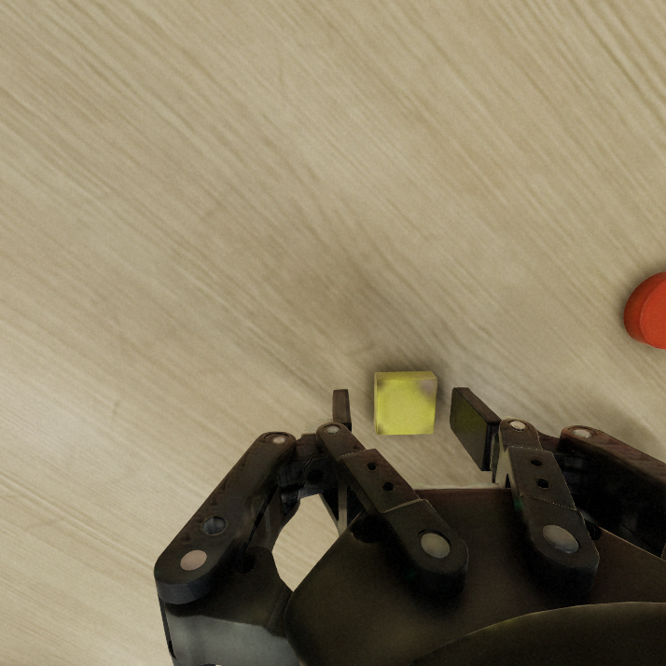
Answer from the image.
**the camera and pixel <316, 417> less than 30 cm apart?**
yep

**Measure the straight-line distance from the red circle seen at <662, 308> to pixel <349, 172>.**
15.6 cm

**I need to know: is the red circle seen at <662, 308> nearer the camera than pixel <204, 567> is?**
nope

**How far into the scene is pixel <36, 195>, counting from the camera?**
15.5 cm

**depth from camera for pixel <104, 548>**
20.0 cm

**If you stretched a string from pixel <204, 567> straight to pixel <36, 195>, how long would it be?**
17.4 cm

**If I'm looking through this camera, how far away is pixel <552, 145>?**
15.4 cm

